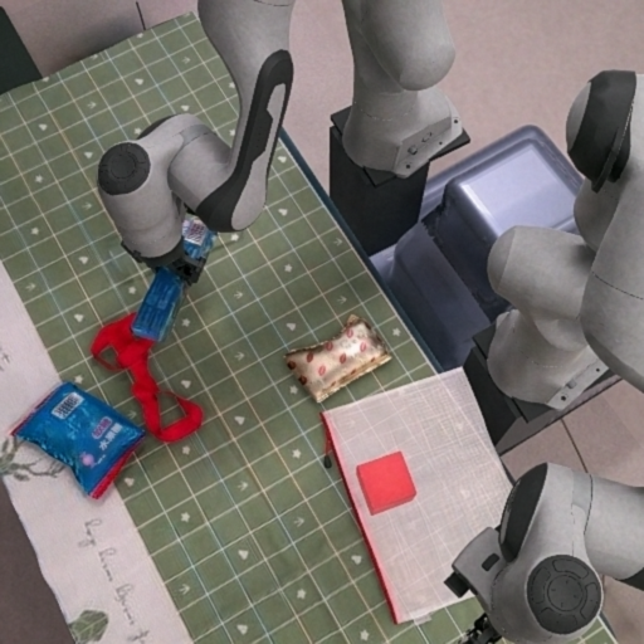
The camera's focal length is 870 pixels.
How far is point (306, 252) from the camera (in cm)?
153.7
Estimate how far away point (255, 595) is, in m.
1.327
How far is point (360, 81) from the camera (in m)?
1.406
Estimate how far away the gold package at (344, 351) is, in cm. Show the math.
Real size ≈ 15.3 cm
Endpoints: (298, 380), (375, 333)
Size in pixels = √((375 - 298)² + (380 - 333)²) = 90 px
Depth = focal length × real size / size in pixels = 870 × 15.3 / 90 = 147.9 cm
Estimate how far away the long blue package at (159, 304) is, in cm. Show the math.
Real size ≈ 5.7 cm
Endpoints: (144, 298), (177, 313)
Size in pixels = √((177 - 144)² + (313 - 298)²) = 36 px
Depth = focal length × real size / size in pixels = 870 × 5.7 / 36 = 137.8 cm
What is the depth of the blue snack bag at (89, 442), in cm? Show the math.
Real size ≈ 17.8 cm
Endpoints: (38, 403), (121, 467)
Size in pixels = √((121 - 38)² + (467 - 403)²) = 105 px
Depth = focal length × real size / size in pixels = 870 × 17.8 / 105 = 147.5 cm
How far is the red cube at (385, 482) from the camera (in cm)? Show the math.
Real size ≈ 7.9 cm
Endpoints: (362, 491), (410, 473)
Size in pixels = √((410 - 362)² + (491 - 473)²) = 51 px
Depth = focal length × real size / size in pixels = 870 × 7.9 / 51 = 134.8 cm
